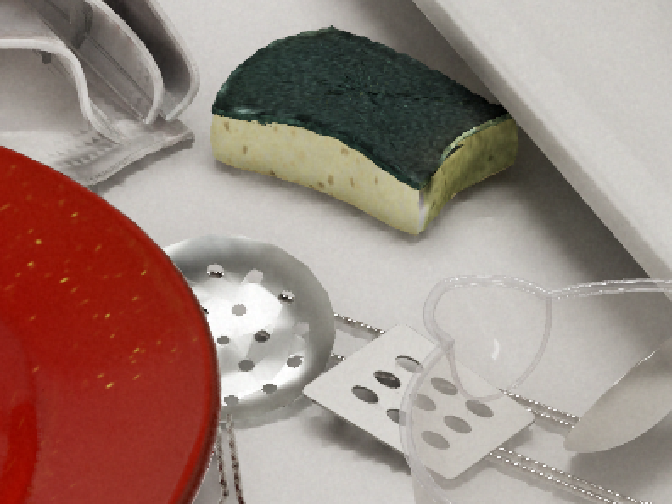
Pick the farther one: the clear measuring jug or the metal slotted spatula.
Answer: the metal slotted spatula
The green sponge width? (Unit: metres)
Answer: approx. 0.067 metres
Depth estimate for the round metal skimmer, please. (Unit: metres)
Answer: approx. 0.667 metres
